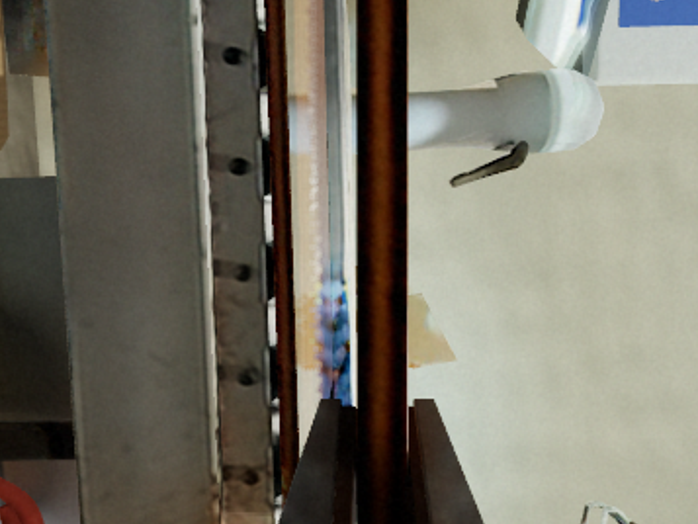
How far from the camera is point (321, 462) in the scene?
0.136 metres

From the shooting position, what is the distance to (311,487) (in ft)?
0.421

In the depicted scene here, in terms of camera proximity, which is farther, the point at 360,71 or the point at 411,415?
the point at 411,415

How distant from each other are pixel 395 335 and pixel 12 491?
1.005 ft

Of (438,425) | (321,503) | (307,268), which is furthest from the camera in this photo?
(307,268)

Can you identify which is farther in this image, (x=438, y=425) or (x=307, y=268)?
(x=307, y=268)

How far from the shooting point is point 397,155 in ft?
0.439

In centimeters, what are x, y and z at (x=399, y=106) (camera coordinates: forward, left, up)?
(13.4, -0.9, 2.7)

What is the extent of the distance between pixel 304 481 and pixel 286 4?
25.2 cm

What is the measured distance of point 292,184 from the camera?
347 millimetres

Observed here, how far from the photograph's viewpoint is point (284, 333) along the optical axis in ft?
1.158

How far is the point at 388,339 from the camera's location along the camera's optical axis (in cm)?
13.5

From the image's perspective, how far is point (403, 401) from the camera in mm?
136

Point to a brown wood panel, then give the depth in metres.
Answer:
[388, 6], 0.133 metres

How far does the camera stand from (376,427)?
0.446 ft

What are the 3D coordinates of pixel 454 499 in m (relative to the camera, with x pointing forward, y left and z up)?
(0.124, -0.017, -0.038)
